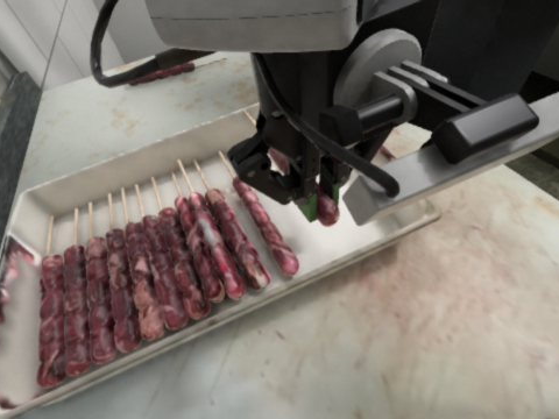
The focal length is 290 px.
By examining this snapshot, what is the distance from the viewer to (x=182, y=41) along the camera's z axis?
89 millimetres

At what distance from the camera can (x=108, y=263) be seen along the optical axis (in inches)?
11.78

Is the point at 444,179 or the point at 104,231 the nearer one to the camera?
the point at 444,179

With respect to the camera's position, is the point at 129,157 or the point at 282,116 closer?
the point at 282,116

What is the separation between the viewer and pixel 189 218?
322mm

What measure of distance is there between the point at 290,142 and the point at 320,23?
0.115m

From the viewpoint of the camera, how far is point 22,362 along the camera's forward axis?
235 mm

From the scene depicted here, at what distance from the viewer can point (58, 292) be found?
28.5cm

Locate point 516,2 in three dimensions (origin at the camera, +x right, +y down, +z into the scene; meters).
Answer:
(0.309, -0.271, 0.404)

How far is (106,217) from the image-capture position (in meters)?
0.364

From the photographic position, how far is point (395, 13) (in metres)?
0.111

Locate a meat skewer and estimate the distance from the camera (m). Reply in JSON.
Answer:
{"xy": [330, 217], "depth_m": 0.249}

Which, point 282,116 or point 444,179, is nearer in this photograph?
point 444,179

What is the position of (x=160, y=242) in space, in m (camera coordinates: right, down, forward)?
(-0.133, 0.037, 0.310)

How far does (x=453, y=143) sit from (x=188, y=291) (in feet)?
0.815

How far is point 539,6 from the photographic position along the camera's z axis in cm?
42.6

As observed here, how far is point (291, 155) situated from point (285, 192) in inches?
1.22

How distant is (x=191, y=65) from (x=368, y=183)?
24.63 inches
